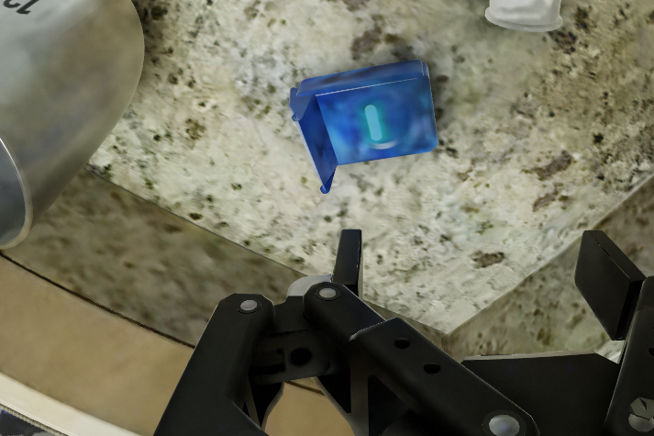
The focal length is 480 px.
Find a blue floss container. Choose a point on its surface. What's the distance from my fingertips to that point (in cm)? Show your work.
Where the fingertips would meet: at (470, 242), depth ≈ 16.7 cm
Blue floss container: at (323, 117), depth ≈ 20.8 cm
Ahead = object depth - fingertip depth = 20.8 - 16.7 = 4.1 cm
Right of the fingertips ≈ -5.8 cm
Down from the fingertips ≈ -5.1 cm
Total distance = √(ahead² + right² + down²) = √(4.1² + (-5.8)² + (-5.1)²) = 8.7 cm
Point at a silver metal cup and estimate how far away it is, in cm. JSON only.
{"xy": [27, 145], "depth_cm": 11.2}
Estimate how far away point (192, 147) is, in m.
0.239
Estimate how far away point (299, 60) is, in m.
0.207
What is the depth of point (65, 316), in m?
0.189
